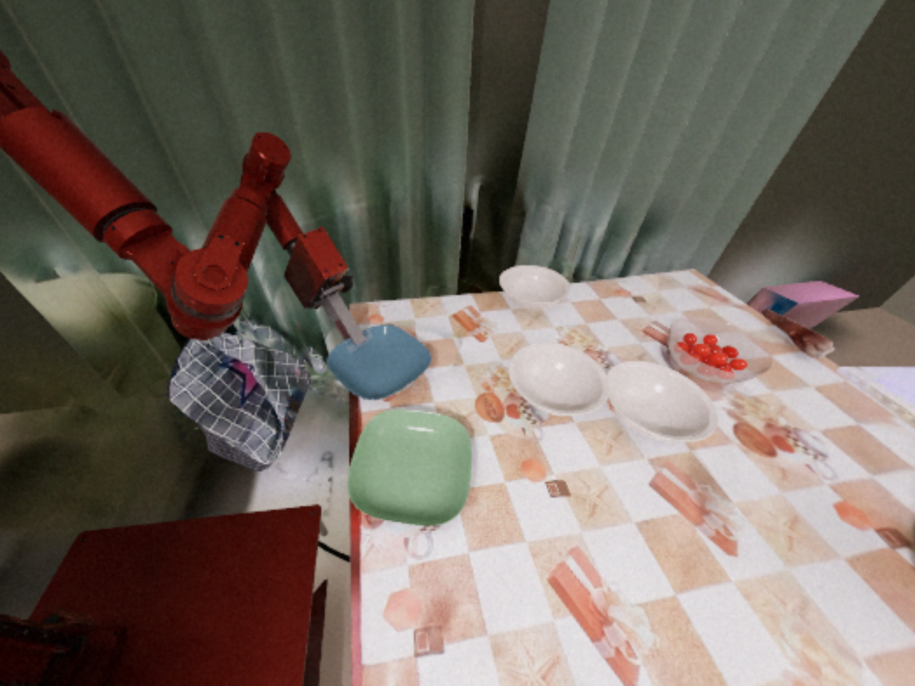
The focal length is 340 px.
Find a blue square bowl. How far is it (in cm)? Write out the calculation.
Pixel: (383, 377)
Edges: (342, 385), (413, 338)
Apparent size = sqrt((413 - 342)^2 + (385 - 338)^2) = 85 px
Real size: about 14.5 cm
Distance = focal length * real size / apparent size = 340 * 14.5 / 85 = 58.0 cm
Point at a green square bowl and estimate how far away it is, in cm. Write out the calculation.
Pixel: (405, 445)
Edges: (352, 458), (471, 475)
Apparent size = sqrt((471 - 352)^2 + (475 - 458)^2) = 120 px
Real size: about 14.6 cm
Distance = focal length * real size / apparent size = 340 * 14.6 / 120 = 41.4 cm
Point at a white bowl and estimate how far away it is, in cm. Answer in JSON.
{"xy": [653, 397], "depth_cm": 50.4}
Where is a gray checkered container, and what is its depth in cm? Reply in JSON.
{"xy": [266, 405], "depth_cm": 102.6}
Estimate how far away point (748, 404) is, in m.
0.50
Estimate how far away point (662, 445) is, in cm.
45.4
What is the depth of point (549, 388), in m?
0.52
